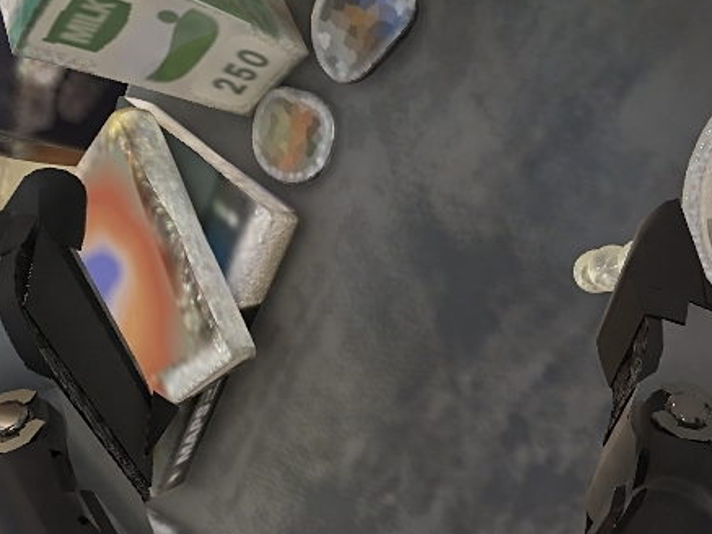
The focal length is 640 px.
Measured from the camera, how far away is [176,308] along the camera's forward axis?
0.347 metres

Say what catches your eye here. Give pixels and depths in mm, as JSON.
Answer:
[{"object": "small oval disc", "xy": [354, 35], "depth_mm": 326}, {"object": "small rounded disc", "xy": [300, 150], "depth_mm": 348}]

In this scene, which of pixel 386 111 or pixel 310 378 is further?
pixel 310 378

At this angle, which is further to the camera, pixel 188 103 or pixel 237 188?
pixel 188 103

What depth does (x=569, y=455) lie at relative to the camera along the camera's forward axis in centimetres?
27.0

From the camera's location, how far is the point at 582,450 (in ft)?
0.874

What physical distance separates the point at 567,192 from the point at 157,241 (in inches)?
8.47

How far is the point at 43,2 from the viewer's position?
0.251 m

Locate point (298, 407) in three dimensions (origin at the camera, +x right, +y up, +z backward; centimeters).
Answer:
(-3.3, -8.2, -36.2)

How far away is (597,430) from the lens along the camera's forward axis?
26.3cm

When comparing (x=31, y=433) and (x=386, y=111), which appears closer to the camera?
(x=31, y=433)

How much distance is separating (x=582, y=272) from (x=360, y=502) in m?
0.196

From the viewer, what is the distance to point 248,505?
39.1 cm

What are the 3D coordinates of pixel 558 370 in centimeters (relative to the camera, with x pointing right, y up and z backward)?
(8.7, -4.6, -27.2)

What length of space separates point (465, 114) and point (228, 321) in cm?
15.9

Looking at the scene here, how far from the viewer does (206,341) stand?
33.5 centimetres

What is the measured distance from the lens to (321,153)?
340 mm

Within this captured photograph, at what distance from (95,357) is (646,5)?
238 mm
